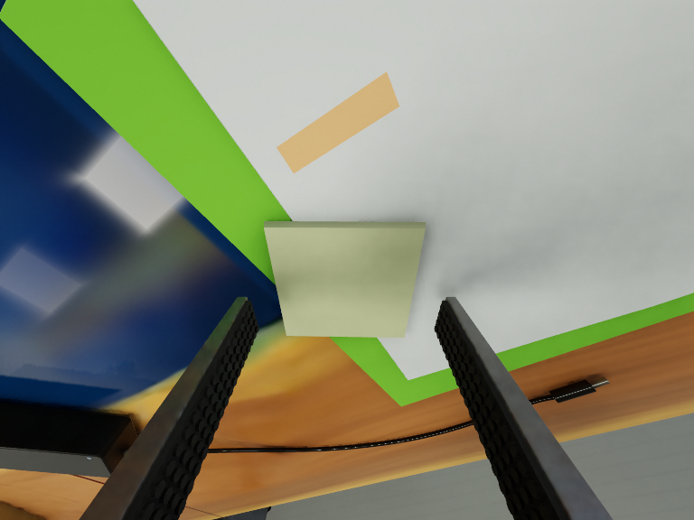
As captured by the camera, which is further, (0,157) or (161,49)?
(0,157)

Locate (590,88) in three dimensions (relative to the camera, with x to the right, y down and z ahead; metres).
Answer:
(0.090, -0.064, 0.086)

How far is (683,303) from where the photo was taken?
0.143 meters

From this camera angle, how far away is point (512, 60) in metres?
0.082

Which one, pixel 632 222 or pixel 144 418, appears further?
pixel 144 418

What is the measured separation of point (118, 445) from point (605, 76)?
0.397 meters

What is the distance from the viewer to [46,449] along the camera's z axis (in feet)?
0.602

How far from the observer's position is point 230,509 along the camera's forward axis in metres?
0.371

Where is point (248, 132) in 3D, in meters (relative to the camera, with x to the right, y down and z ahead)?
(-0.040, -0.052, 0.093)

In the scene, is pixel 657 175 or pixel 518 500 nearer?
pixel 518 500

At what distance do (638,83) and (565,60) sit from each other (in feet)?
0.101

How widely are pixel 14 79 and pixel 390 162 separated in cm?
14.8

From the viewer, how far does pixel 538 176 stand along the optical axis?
0.102 m

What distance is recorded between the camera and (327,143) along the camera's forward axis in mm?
95

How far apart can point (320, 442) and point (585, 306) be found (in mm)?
264

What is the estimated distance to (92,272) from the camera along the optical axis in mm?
133

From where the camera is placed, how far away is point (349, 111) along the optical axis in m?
0.089
